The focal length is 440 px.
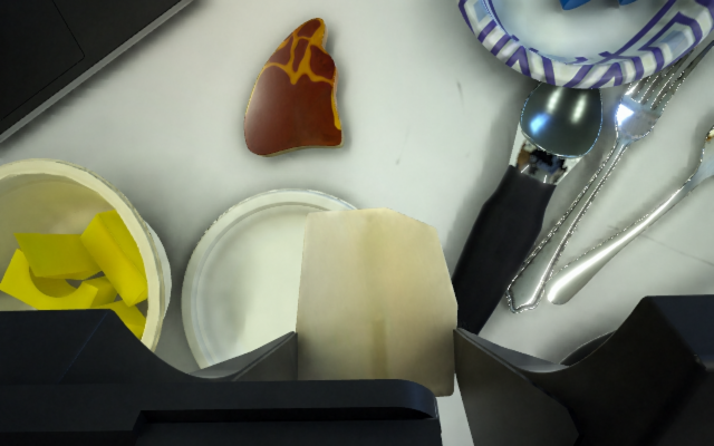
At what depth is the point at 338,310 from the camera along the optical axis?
162 mm

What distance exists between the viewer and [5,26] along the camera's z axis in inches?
12.06

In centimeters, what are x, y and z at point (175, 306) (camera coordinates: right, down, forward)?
(-12.7, 5.8, 30.5)

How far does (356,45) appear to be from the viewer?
11.20 inches

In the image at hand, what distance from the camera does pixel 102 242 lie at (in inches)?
11.34

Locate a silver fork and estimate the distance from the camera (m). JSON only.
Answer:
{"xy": [634, 123], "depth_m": 0.256}

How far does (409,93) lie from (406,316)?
0.168m

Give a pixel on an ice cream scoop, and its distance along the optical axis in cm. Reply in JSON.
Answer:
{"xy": [489, 246], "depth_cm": 25.0}

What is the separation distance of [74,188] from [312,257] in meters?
0.196

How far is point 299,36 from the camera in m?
0.278

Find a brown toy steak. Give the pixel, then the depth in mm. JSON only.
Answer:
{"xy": [291, 75], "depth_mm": 279}

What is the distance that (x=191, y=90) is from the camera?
0.988ft

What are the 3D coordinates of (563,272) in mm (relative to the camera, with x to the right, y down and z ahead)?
(126, 30, 264)

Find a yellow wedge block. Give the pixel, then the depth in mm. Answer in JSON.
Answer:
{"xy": [57, 262], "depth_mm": 268}

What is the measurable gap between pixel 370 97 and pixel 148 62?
6.28 inches

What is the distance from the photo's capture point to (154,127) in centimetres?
30.6

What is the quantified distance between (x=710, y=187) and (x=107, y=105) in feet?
1.294

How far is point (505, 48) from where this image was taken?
0.771 ft

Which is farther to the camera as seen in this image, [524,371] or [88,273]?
[88,273]

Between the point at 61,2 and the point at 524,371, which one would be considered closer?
the point at 524,371

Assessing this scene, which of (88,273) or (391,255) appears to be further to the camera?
(88,273)
